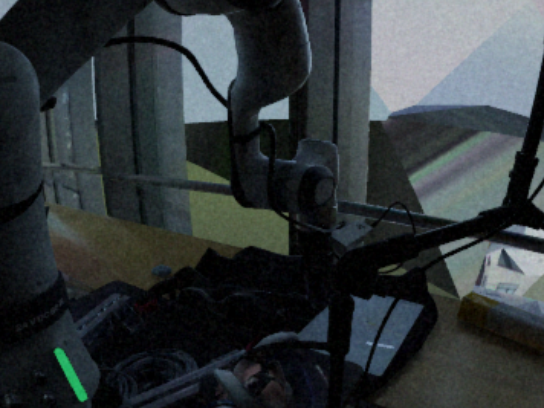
From where the camera stands, is the point at (249, 289) or the coiled grey cable at (178, 356) closer?
coiled grey cable at (178, 356)

What's the 3D distance the point at (69, 275) to the coiled grey cable at (178, 356) in meters?
0.789

What distance separates the point at (249, 321) from the point at (249, 289) in meters?
0.171

depth from camera for the point at (205, 382)
Report lengths in meters.
0.432

Between the point at (249, 321) and the point at (69, 275), which is nearer the lens?
point at (249, 321)

What's the depth to the point at (295, 20) in meters?
0.544

